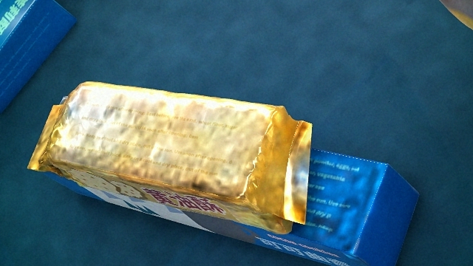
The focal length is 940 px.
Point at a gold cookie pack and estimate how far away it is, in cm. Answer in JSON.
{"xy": [234, 140], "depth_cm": 48.7}
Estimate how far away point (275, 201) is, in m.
0.481
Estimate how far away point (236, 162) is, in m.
0.481
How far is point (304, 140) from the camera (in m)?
0.488
